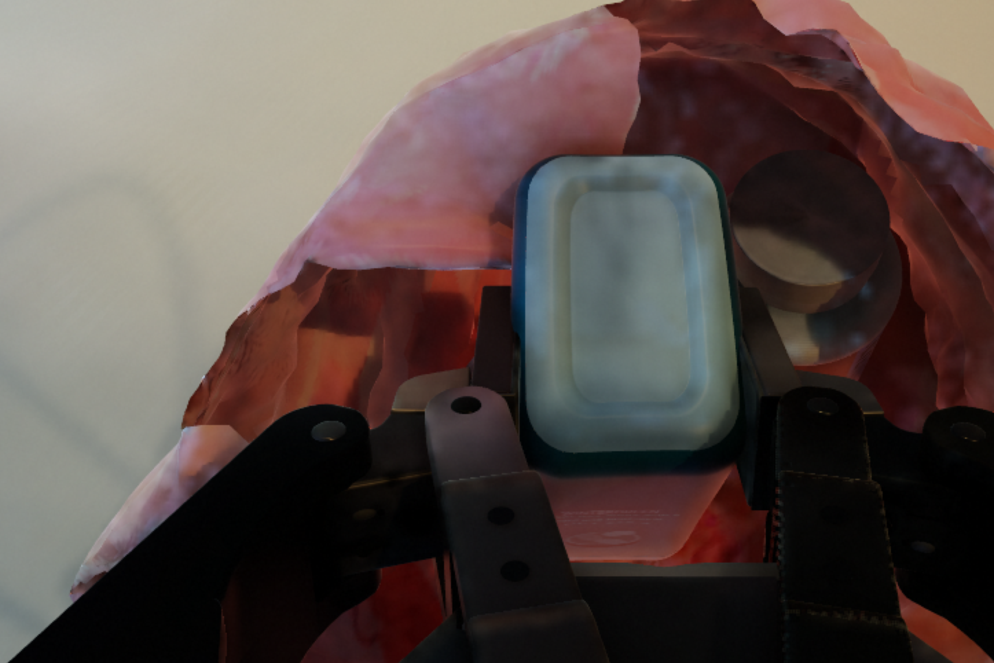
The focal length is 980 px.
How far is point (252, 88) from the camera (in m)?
0.410
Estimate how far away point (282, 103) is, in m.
0.405
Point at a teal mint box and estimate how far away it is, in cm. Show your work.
Location: (623, 392)
Edges: (521, 360), (739, 351)
Span in pixels = sqrt((739 - 521)^2 + (360 - 351)^2) = 218 px
Real span ≈ 3.5 cm
Depth = focal length * real span / span in pixels = 980 * 3.5 / 218 = 15.7 cm
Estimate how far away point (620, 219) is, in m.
0.170
